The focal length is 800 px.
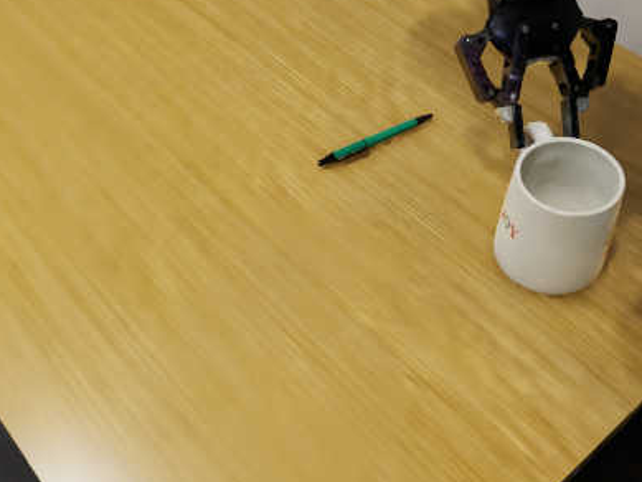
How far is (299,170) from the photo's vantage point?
813mm

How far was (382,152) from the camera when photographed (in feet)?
2.703

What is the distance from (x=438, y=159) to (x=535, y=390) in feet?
0.887

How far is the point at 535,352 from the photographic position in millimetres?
668

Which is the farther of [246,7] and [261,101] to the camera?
[246,7]

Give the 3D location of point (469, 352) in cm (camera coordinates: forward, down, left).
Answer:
(67.1, 9.4, -12.5)

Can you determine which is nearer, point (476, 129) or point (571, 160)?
point (571, 160)

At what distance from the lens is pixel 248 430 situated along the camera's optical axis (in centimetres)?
63.6

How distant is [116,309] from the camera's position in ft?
2.347

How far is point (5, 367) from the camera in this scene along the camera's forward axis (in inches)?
26.88

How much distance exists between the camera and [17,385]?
67.1cm

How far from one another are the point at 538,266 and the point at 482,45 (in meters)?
0.194

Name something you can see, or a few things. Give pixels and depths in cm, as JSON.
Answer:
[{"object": "green pen", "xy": [350, 149], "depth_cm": 81.3}, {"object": "white mug", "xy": [553, 180], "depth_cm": 72.0}]

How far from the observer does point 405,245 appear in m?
0.746

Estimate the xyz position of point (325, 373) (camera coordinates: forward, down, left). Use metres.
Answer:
(0.664, 0.110, -0.004)

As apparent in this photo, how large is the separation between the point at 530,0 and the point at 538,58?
49 mm

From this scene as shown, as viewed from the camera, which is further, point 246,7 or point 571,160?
point 246,7

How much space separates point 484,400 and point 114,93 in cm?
53.6
